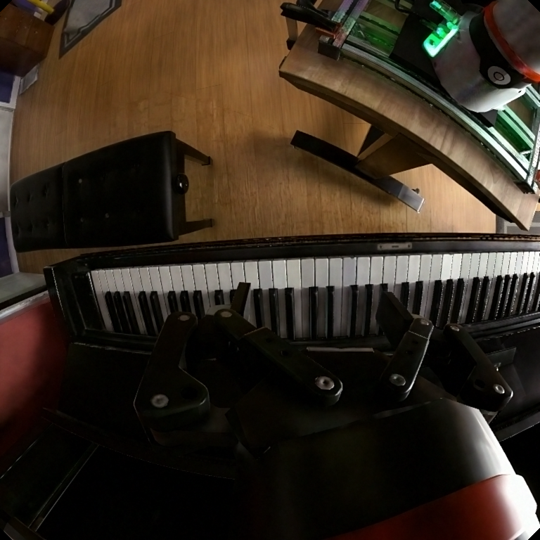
### Gripper pointing at the spot at [280, 279] with under 2 inches of offset from its axis? Reply YES or NO.
NO.

### To center the gripper on the spot at [474, 249], go left or right?
right

### Left of the end effector or right of it, where's the spot at [359, 284]?
right

### Would the spot at [474, 249] remain out ahead of the end effector after it moves 20 inches forward? Reply YES or NO.
NO.

